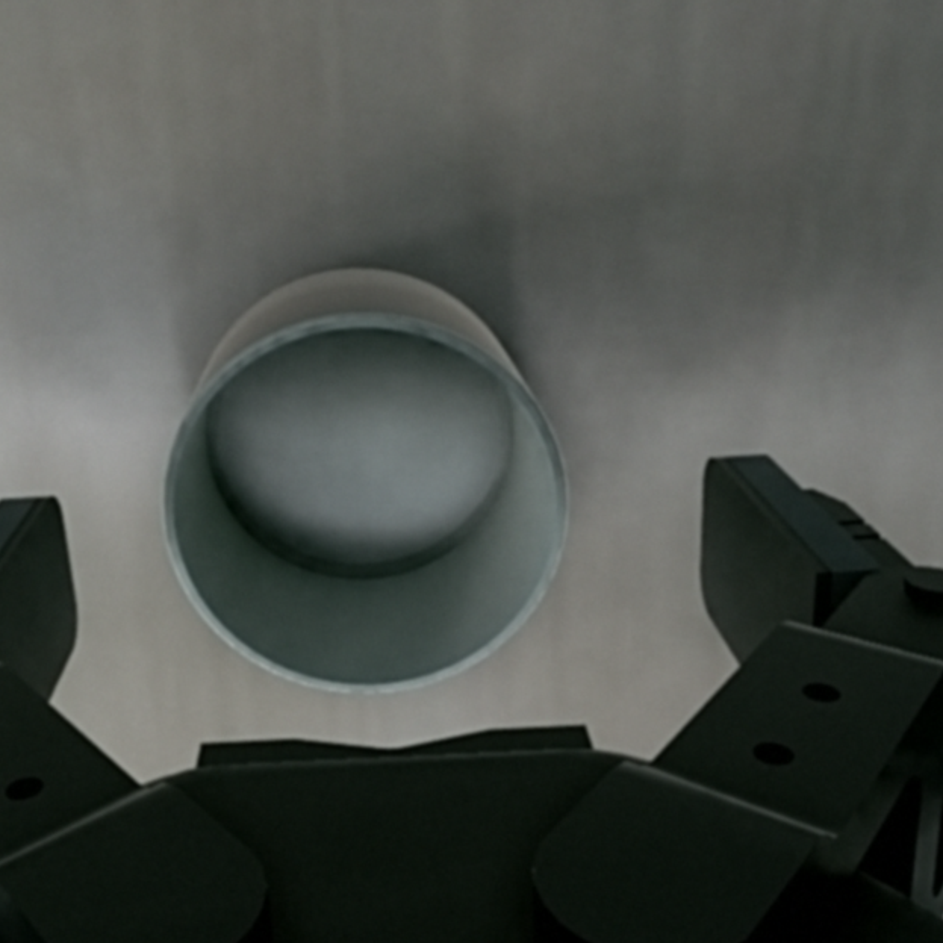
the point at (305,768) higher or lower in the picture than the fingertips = lower
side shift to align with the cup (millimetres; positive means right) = -7
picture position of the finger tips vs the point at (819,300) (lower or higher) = lower
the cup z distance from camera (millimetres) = 201
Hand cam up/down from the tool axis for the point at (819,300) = up
